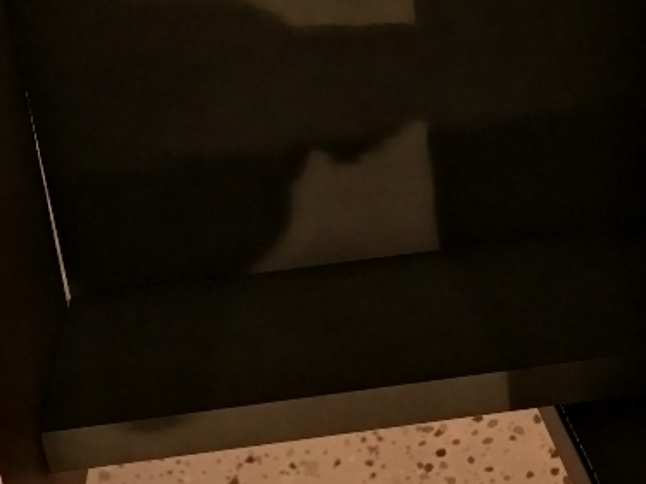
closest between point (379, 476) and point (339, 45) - Point (339, 45).
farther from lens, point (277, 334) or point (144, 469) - Point (144, 469).
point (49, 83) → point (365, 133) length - 0.12 m.
